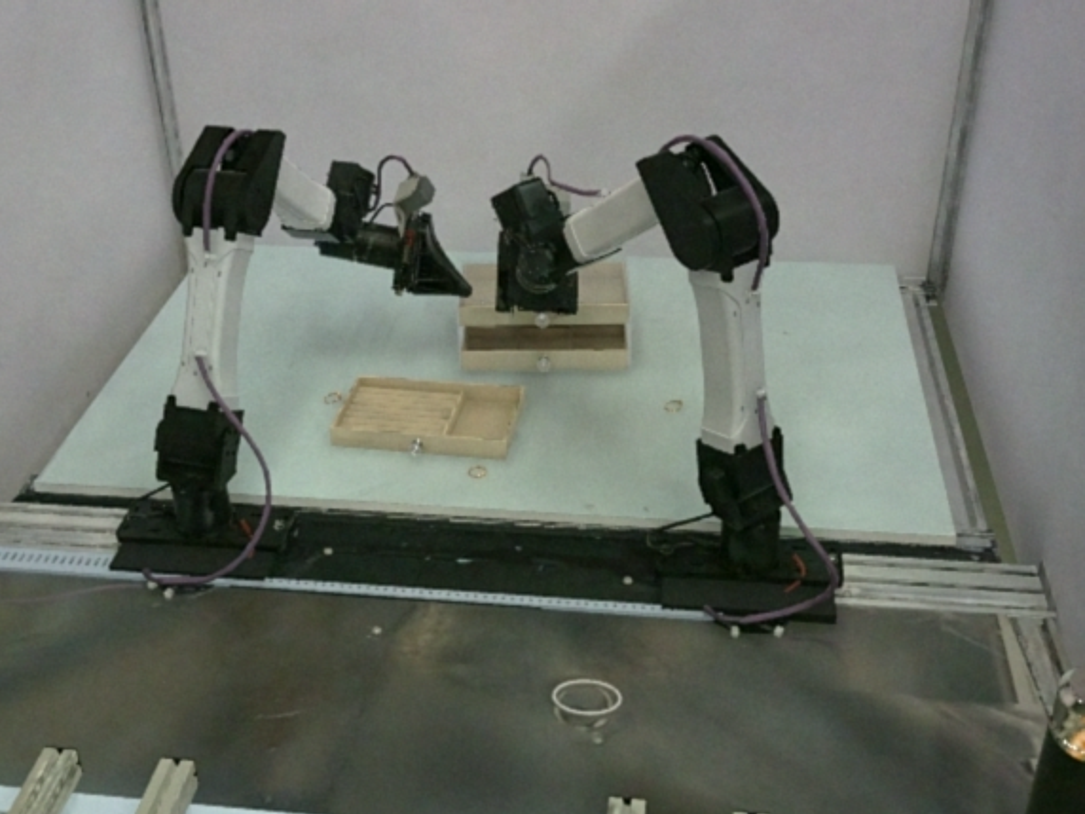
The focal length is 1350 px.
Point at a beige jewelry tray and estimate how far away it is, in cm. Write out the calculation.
Location: (431, 424)
Opposite edges: (338, 412), (517, 424)
Span in pixels = √((517 - 338)² + (424 - 412)²) = 179 px
Physical span ≈ 23.8 cm
Depth = focal length × physical span / span in pixels = 1350 × 23.8 / 179 = 179.5 cm
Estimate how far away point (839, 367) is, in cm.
182.8
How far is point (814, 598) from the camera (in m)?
1.35
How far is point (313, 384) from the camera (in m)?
1.84
